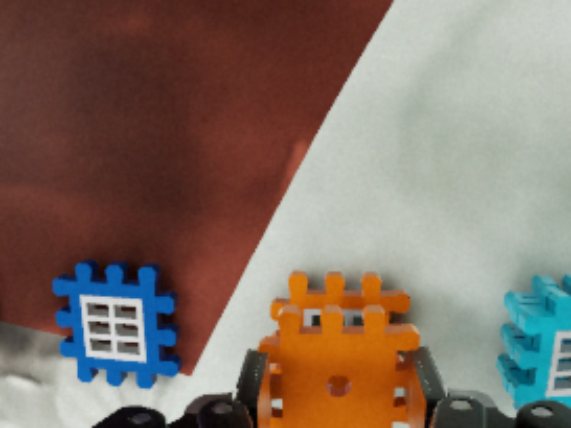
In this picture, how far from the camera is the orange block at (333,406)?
16.1 centimetres

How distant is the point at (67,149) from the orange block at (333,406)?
12.9 centimetres

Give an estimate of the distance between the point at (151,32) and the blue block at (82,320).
10.8 centimetres

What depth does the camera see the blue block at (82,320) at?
19.3 centimetres

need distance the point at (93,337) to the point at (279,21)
13.2 centimetres

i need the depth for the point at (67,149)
19.1 centimetres

